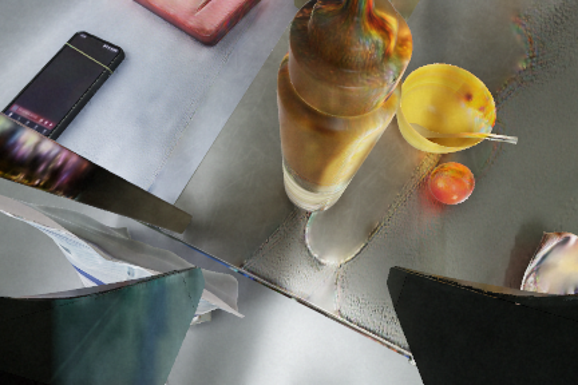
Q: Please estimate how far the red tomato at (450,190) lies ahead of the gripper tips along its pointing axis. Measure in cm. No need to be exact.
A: 17 cm
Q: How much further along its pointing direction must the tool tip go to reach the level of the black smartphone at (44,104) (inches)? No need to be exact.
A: 11 in
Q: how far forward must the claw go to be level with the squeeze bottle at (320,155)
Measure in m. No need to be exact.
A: 0.06 m
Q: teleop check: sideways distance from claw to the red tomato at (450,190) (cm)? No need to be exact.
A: Right by 17 cm
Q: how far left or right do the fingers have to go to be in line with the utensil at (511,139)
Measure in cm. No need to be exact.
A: Right by 22 cm
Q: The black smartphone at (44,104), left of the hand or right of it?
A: Left
